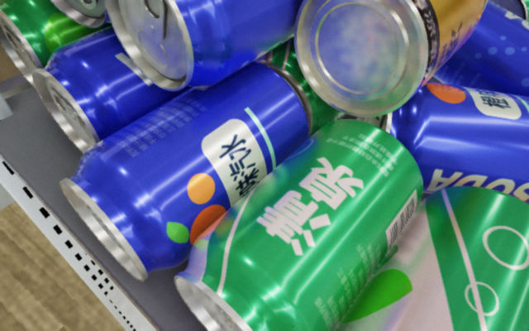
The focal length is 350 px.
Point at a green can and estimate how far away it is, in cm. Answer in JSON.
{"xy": [261, 271], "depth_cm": 11.6}
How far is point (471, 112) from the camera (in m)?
0.182
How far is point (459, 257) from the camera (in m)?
0.128
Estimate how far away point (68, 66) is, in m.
0.166
